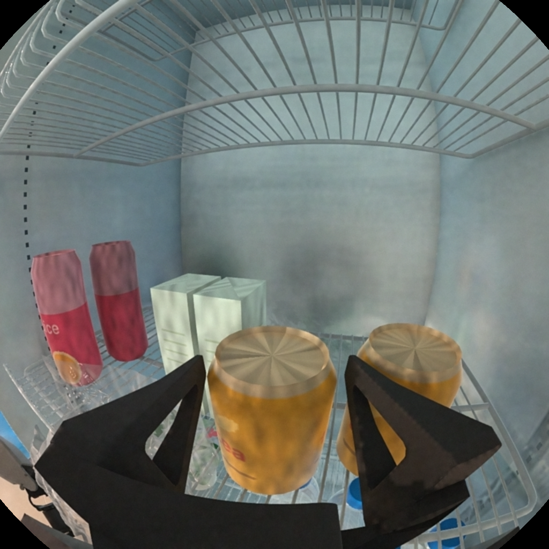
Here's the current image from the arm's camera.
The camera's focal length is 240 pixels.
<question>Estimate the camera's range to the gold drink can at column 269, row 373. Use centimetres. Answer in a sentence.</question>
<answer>Along the camera's viewing axis, the gold drink can at column 269, row 373 is 9.5 cm out.</answer>
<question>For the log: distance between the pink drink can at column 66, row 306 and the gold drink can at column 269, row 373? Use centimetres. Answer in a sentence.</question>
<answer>A straight line from the pink drink can at column 66, row 306 to the gold drink can at column 269, row 373 would be 18.9 cm long.</answer>
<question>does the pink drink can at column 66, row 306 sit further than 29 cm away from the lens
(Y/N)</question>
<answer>N.</answer>
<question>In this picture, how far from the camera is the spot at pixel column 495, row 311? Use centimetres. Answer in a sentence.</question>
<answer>The spot at pixel column 495, row 311 sits 18.3 cm from the camera.</answer>
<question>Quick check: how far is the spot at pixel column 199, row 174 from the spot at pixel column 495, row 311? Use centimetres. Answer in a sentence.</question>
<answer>distance from the spot at pixel column 199, row 174 to the spot at pixel column 495, row 311 is roughly 54.8 cm</answer>
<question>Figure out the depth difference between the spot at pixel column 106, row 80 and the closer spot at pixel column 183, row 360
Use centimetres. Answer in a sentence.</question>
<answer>Taking the spot at pixel column 183, row 360 as the reference, the spot at pixel column 106, row 80 is farther away by 7.7 cm.</answer>
